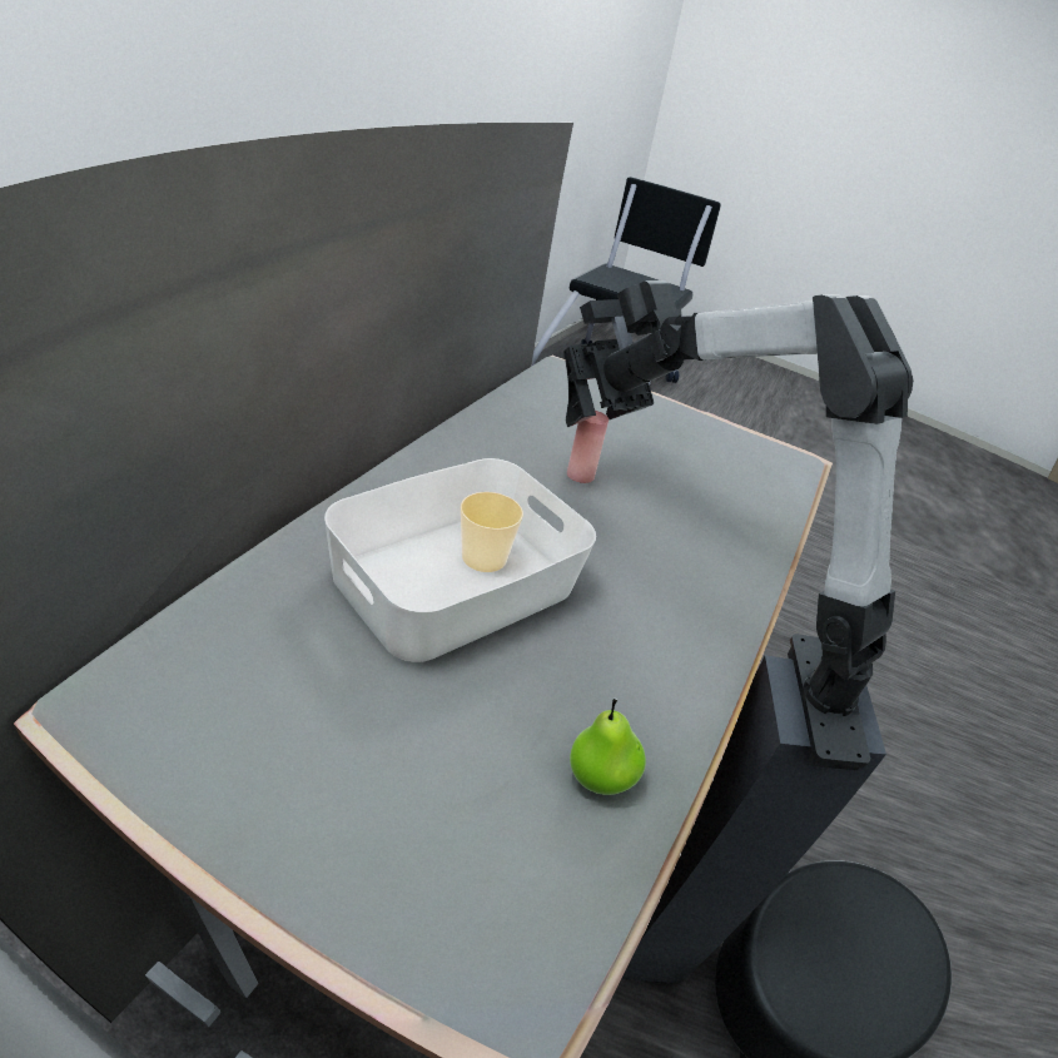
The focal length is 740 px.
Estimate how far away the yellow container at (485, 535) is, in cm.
93.7
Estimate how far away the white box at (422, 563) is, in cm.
91.7
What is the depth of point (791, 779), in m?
0.79
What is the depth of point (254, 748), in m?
0.64
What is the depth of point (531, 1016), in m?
0.47
